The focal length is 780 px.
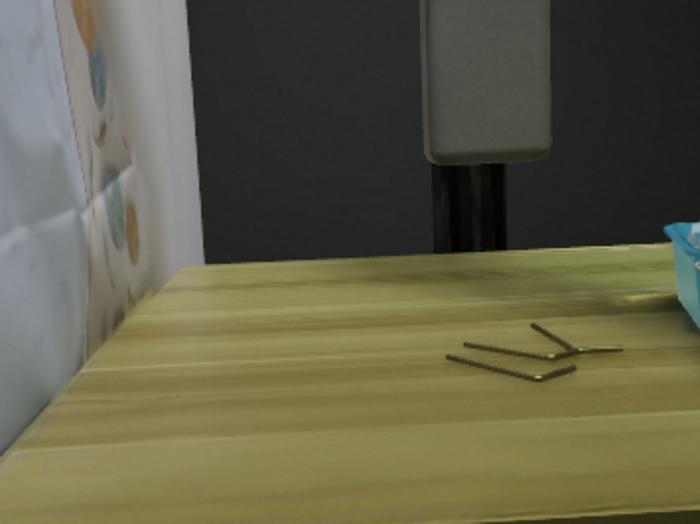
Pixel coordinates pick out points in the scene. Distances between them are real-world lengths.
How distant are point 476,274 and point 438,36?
35.8cm

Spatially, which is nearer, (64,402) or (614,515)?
(614,515)

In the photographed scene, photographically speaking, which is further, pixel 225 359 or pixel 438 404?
pixel 225 359

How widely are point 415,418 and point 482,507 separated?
0.368 ft

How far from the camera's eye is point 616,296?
0.770 meters

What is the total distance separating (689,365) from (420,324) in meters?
0.218

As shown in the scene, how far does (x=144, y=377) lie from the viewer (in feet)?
1.859

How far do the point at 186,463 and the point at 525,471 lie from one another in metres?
0.175

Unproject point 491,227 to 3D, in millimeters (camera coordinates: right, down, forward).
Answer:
(221, -54, 1239)

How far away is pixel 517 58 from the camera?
1.068 metres

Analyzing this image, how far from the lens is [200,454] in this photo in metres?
0.429

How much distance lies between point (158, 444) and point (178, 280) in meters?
0.506

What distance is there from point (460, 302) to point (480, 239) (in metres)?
0.474

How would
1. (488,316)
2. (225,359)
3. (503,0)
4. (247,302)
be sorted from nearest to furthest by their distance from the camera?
1. (225,359)
2. (488,316)
3. (247,302)
4. (503,0)

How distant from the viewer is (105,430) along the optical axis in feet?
1.532

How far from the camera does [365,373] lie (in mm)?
560

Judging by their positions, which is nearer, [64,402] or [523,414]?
[523,414]

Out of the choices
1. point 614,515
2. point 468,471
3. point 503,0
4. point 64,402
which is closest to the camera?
point 614,515

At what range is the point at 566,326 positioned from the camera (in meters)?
0.669

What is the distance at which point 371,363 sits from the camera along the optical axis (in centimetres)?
58.3

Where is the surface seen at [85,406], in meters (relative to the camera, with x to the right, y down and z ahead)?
(-0.173, 0.095, 0.509)

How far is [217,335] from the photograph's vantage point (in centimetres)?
67.5

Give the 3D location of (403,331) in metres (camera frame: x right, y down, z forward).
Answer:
(0.044, 0.059, 0.667)
